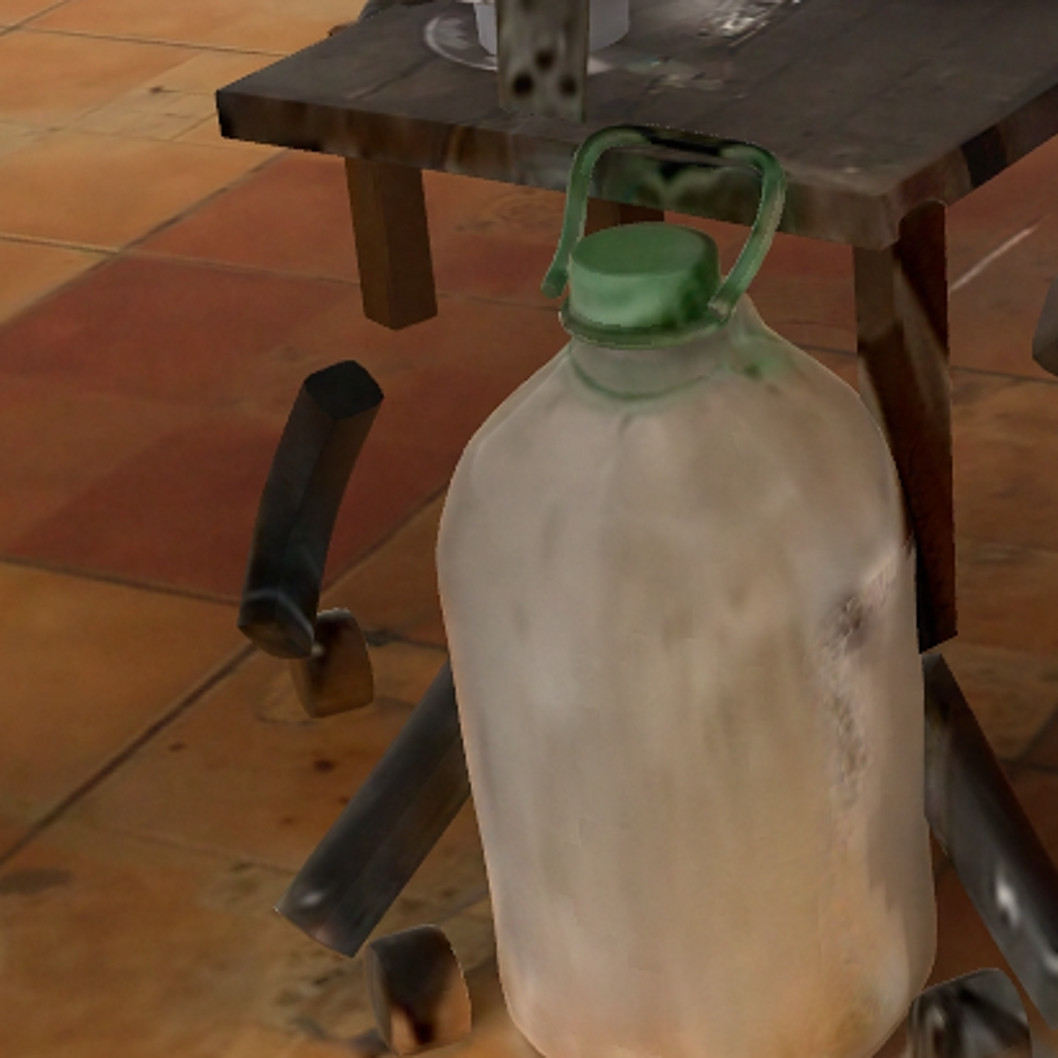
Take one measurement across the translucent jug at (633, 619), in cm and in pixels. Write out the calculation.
True span ≈ 16.8 cm
Edges: (445, 631), (916, 602)
Span in the image = √((916 − 445)² + (631 − 602)²) = 472 px
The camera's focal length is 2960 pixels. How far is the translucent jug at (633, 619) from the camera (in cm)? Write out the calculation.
Distance = focal length × true span ÷ span in the image = 2960 × 16.8 ÷ 472 = 105.4 cm
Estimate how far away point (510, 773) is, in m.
1.065
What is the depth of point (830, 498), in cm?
101.2
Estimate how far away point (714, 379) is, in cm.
100.9
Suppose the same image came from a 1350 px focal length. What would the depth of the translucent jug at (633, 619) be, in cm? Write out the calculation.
Distance = focal length × true span ÷ span in the image = 1350 × 16.8 ÷ 472 = 48.1 cm
